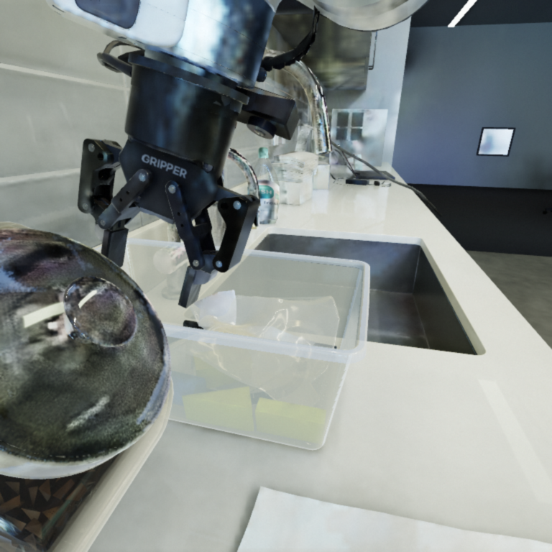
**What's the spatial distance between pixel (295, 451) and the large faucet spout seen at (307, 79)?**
0.554 meters.

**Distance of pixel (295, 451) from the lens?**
0.307 meters.

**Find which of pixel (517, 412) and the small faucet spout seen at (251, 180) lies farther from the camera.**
The small faucet spout seen at (251, 180).

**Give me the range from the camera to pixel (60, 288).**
0.185 meters.

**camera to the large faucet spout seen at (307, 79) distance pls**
0.592 meters.

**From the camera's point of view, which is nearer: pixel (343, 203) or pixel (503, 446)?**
Pixel (503, 446).

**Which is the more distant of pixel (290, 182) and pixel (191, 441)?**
Pixel (290, 182).

